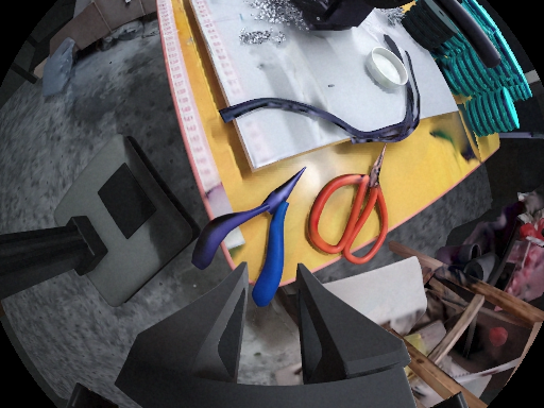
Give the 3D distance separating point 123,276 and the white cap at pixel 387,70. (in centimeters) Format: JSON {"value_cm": 81.7}
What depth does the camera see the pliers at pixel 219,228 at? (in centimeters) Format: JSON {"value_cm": 14.7}
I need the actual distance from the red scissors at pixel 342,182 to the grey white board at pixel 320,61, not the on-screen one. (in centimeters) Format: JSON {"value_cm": 11.8}
